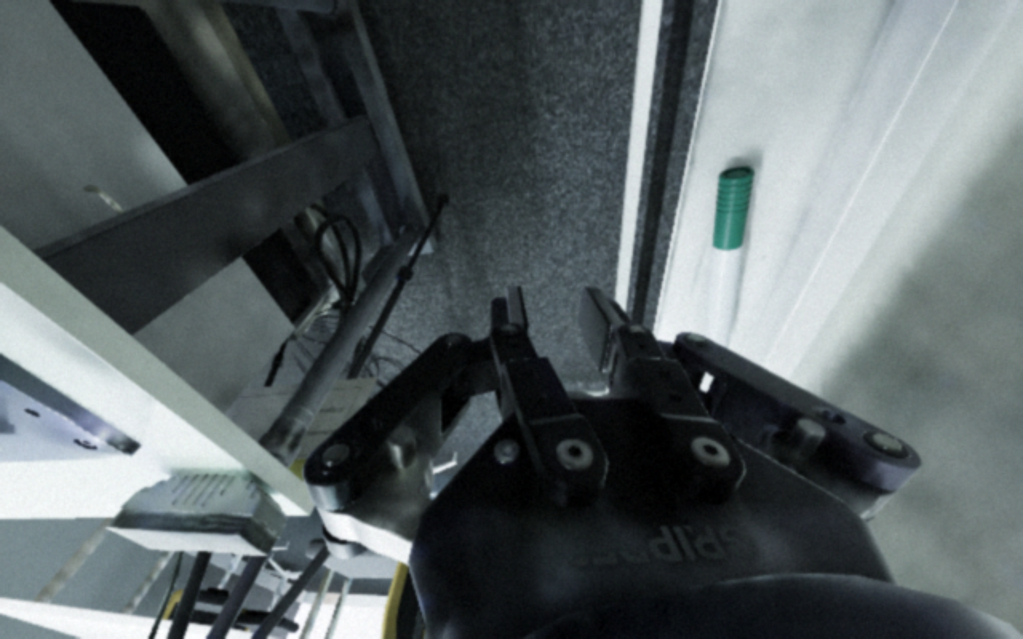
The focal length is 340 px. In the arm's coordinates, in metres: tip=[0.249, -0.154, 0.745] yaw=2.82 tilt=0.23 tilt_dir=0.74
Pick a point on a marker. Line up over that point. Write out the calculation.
Marker: pixel (713, 328)
Where the gripper would land: (540, 95)
Offset right in the image: about 0.124 m
Offset up in the image: about -0.056 m
Image right, in the arm's axes = (cos(yaw), sin(yaw)) = (cos(2.82), sin(2.82)) = (-0.949, 0.316)
Image up, in the arm's axes = (-sin(yaw), cos(yaw)) = (-0.316, -0.949)
Move = offset right * image right + offset up * image up = 0.124 * (-0.949, 0.316) + (-0.056) * (-0.316, -0.949) = (-0.100, 0.092) m
Target = tip + move = (0.249, -0.154) + (-0.100, 0.092) = (0.149, -0.062) m
Length of the move = sqrt((-0.100)^2 + 0.092^2) = 0.136 m
Lined up already (within 0.02 m)? 0.136 >= 0.02, so no
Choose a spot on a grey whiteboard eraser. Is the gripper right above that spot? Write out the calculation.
Grey whiteboard eraser: pixel (160, 524)
Where the gripper would land: (540, 95)
Offset right in the image: about -0.331 m
Offset up in the image: about -0.260 m
Image right, in the arm's axes = (cos(yaw), sin(yaw)) = (cos(2.82), sin(2.82)) = (-0.949, 0.316)
Image up, in the arm's axes = (-sin(yaw), cos(yaw)) = (-0.316, -0.949)
Move = offset right * image right + offset up * image up = -0.331 * (-0.949, 0.316) + (-0.260) * (-0.316, -0.949) = (0.396, 0.142) m
Target = tip + move = (0.249, -0.154) + (0.396, 0.142) = (0.645, -0.012) m
Length of the move = sqrt(0.396^2 + 0.142^2) = 0.421 m
Lined up (within 0.02 m)? 0.421 >= 0.02, so no
